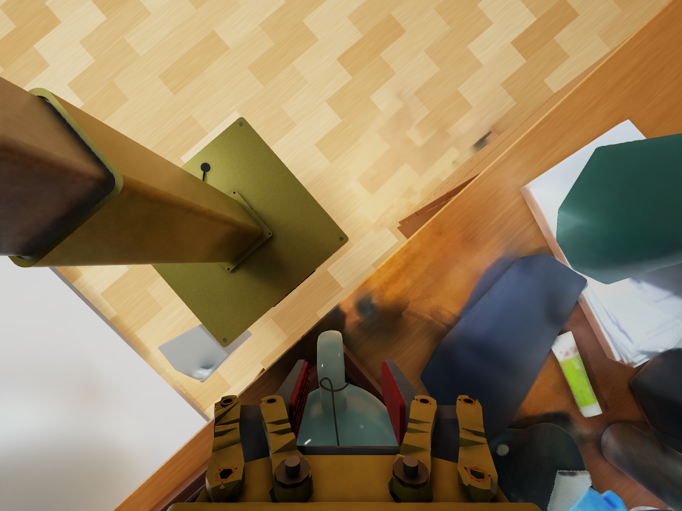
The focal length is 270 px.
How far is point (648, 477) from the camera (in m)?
0.271
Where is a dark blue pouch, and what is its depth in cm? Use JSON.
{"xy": [510, 361], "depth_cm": 30.5}
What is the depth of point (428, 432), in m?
0.097
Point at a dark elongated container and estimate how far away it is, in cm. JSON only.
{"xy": [648, 465], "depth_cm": 27.4}
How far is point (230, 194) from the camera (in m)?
0.788
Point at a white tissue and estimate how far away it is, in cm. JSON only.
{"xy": [566, 479], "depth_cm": 27.1}
